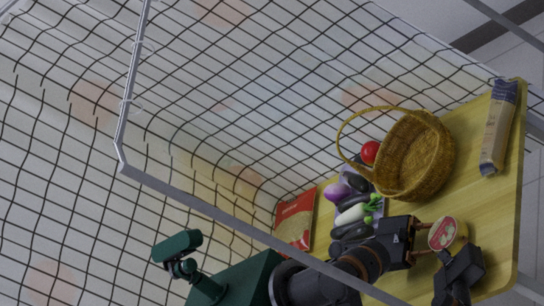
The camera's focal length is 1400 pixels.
Prompt: Report the depth value at the red pasta bag seen at column 290, row 232.
Response: The camera is 4.06 m from the red pasta bag seen at column 290, row 232.

Prompt: What's the distance to the white radish seen at column 360, row 213 from the camera position?
Response: The depth is 3.82 m.

Prompt: how far away is the wicker basket seen at column 402, row 158 from the camera in this shot
Response: Around 3.80 m.

